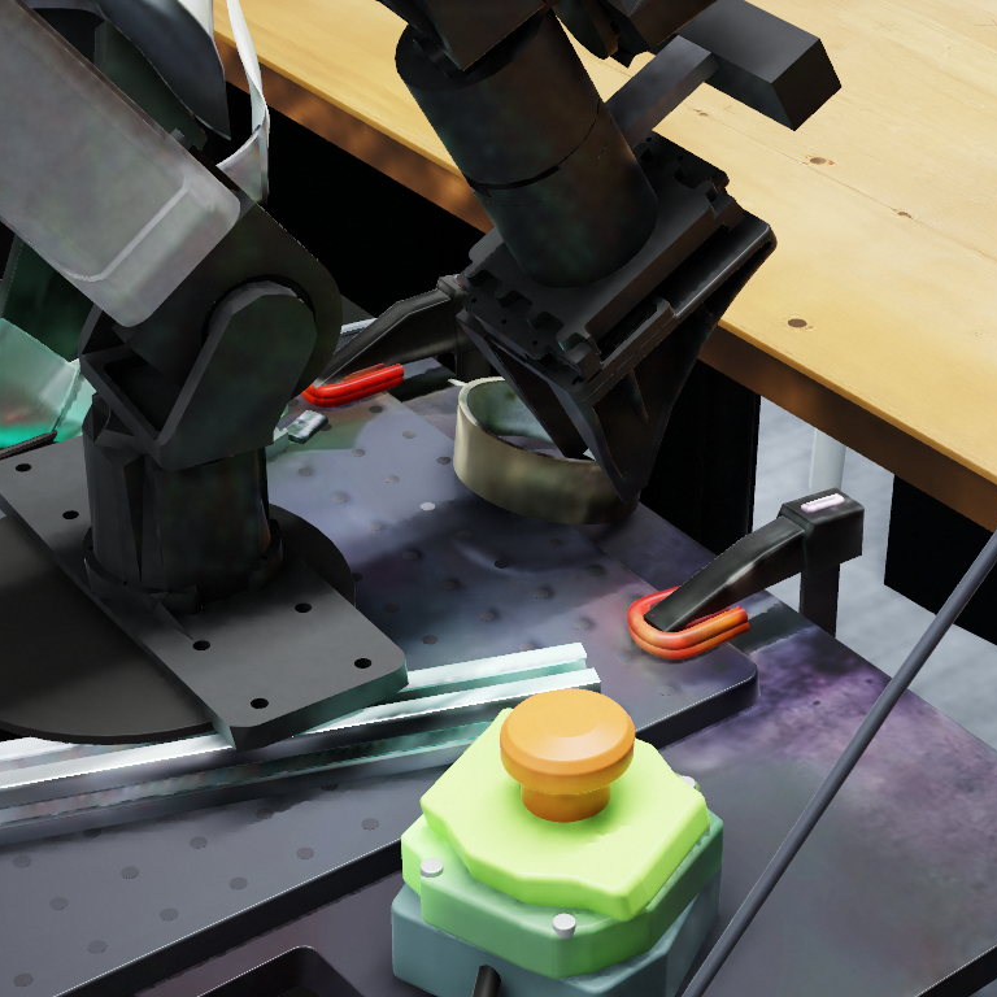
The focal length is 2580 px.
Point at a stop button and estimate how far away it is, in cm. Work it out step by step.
Location: (630, 845)
Edges: (401, 843), (723, 843)
Apparent size = 723 − 401 = 322 px
Real size ≈ 10.1 cm
Depth = focal length × real size ÷ apparent size = 2580 × 10.1 ÷ 322 = 80.9 cm
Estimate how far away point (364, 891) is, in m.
0.85
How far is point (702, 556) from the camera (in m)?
1.03
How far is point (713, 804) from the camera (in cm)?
89.9
